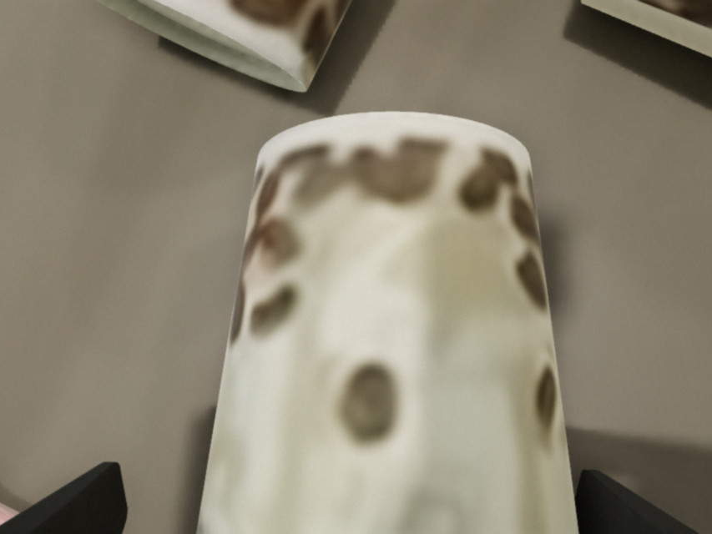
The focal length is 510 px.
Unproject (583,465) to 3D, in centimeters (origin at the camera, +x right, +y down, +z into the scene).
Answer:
(5.7, 5.0, 12.8)

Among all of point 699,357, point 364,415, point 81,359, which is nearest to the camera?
point 364,415

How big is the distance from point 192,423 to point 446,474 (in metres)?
0.095

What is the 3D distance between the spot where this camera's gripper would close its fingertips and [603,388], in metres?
0.069

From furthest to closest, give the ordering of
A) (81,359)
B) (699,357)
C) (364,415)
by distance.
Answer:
1. (81,359)
2. (699,357)
3. (364,415)

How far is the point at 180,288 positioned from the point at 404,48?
9.0 centimetres

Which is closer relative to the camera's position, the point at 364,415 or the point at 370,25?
the point at 364,415

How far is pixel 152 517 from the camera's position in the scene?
0.472 ft

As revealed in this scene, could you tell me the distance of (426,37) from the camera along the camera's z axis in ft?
0.451

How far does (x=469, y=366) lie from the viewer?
0.241ft

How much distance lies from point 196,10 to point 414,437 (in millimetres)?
81

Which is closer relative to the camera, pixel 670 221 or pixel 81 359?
pixel 670 221

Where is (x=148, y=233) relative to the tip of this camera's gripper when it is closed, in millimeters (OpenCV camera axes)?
(-59, -54, 44)

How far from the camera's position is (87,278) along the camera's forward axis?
5.87 inches

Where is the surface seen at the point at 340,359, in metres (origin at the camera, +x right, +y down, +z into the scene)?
(-0.002, 0.013, 0.073)

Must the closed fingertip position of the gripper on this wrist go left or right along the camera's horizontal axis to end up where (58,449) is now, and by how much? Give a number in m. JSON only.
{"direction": "left", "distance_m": 0.086}

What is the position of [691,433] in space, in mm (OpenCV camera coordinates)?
(81, 40, 125)

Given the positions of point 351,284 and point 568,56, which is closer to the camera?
point 351,284

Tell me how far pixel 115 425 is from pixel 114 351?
0.021 m

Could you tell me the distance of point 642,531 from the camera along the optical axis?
81mm

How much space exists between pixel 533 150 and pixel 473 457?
8.9 cm

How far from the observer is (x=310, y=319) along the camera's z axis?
77mm

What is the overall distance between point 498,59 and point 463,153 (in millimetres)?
67

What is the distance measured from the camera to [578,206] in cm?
13.1

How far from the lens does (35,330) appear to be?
0.495 ft

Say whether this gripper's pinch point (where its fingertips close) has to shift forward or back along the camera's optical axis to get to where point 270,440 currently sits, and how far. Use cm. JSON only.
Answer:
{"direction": "back", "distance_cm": 2.8}

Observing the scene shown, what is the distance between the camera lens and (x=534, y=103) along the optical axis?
13.3cm
